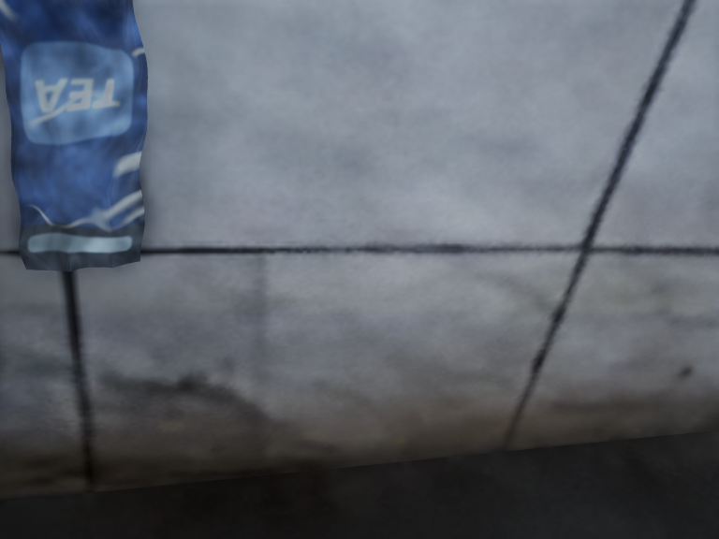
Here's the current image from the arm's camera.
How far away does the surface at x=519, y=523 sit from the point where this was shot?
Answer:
330 millimeters
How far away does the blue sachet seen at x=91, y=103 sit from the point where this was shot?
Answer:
204 millimeters
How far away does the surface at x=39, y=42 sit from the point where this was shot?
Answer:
190 millimeters
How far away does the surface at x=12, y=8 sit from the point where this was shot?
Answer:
184 millimeters
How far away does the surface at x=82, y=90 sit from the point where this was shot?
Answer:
201 millimeters
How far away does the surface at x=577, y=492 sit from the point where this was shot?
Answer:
350 millimeters
